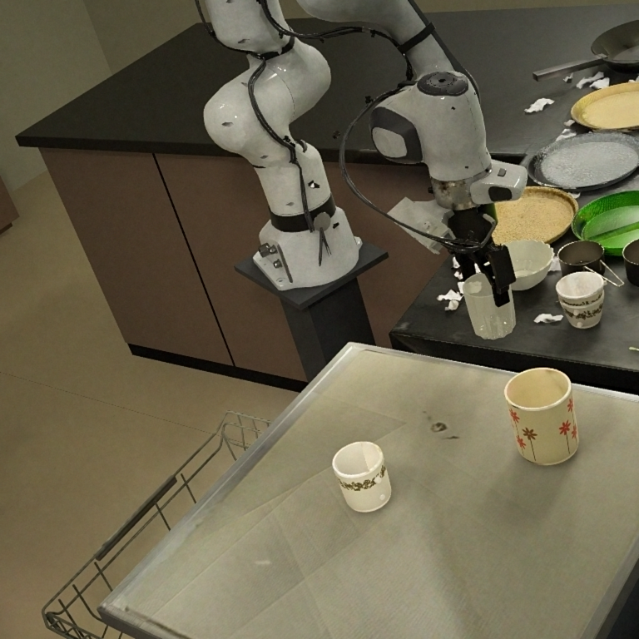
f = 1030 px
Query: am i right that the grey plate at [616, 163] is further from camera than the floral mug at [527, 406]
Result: yes
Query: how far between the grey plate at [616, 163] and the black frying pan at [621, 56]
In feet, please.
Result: 1.7
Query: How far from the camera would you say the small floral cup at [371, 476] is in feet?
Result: 4.3
